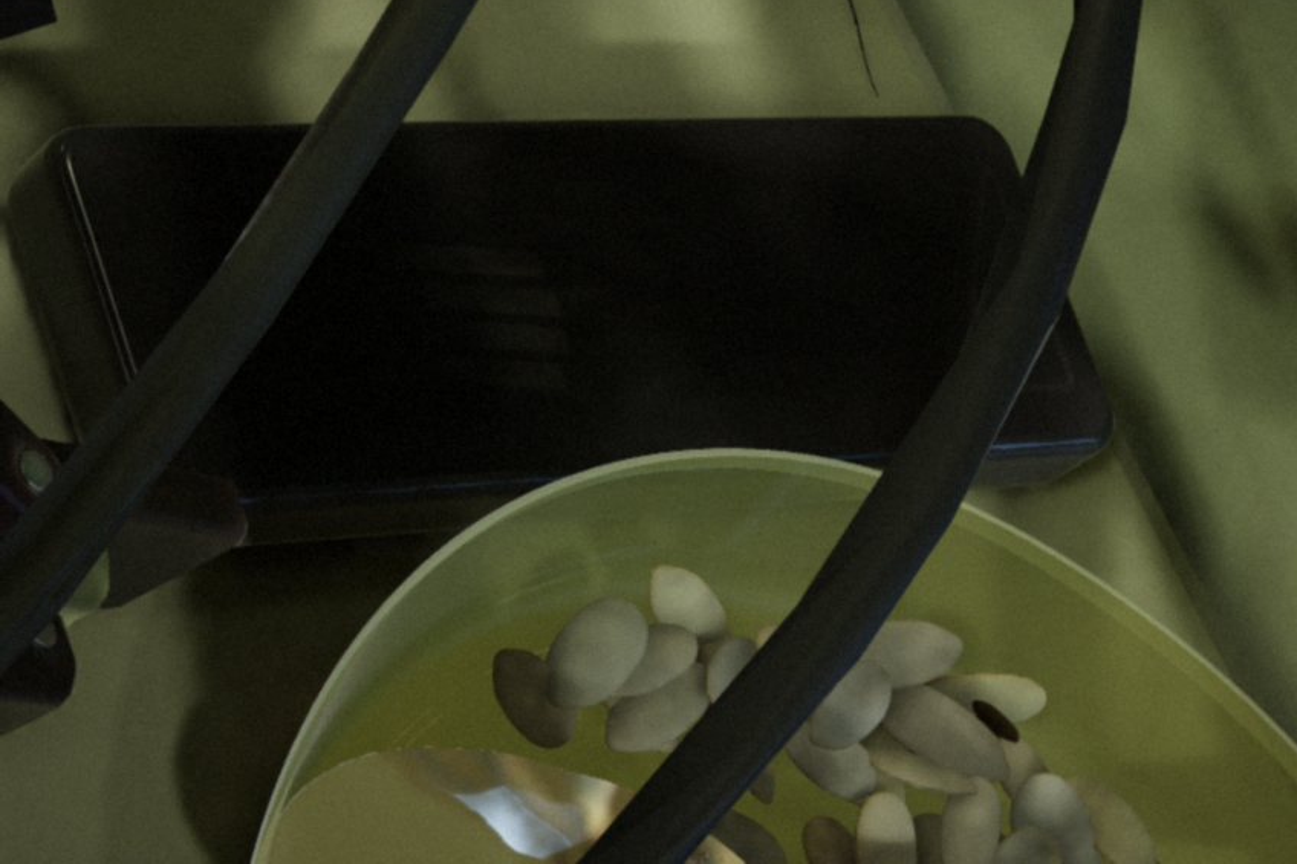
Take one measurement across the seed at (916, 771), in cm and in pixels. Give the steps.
Actual size ≈ 1.6 cm
Edges: (869, 755), (978, 792)
Size in the image = sqrt((978 - 869)^2 + (792 - 755)^2) = 115 px
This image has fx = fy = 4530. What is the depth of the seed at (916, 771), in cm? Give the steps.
Distance from the camera = focal length * actual size / size in the image = 4530 * 1.6 / 115 = 63.0 cm
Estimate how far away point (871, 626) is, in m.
0.25
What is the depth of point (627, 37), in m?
0.63
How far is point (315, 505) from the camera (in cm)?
54.7
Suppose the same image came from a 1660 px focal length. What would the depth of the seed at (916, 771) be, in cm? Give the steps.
Distance from the camera = focal length * actual size / size in the image = 1660 * 1.6 / 115 = 23.1 cm
